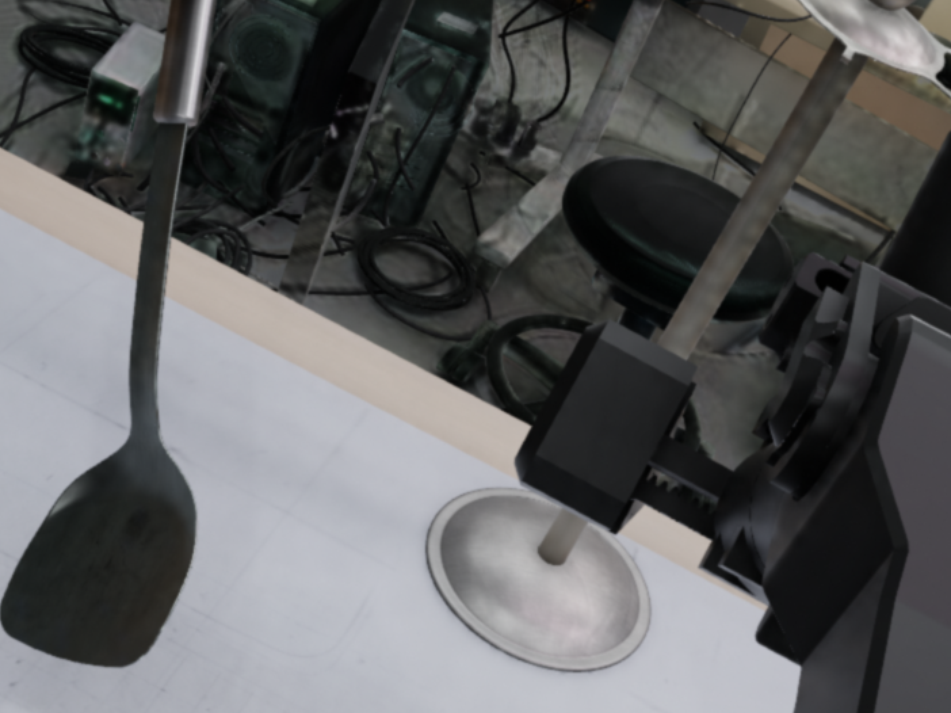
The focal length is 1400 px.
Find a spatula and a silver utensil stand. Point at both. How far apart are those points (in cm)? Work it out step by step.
Spatula: pixel (142, 514), depth ≈ 63.8 cm
Silver utensil stand: pixel (553, 587), depth ≈ 84.7 cm
Difference in the image plane ≈ 19.8 cm
Depth difference = 84.7 − 63.8 = 20.9 cm
Straight-line distance = √(difference in the image plane² + depth difference²) = √(19.8² + 20.9²) = 28.8 cm
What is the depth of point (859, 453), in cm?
26.5
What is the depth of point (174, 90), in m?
0.622
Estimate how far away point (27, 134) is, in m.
2.163
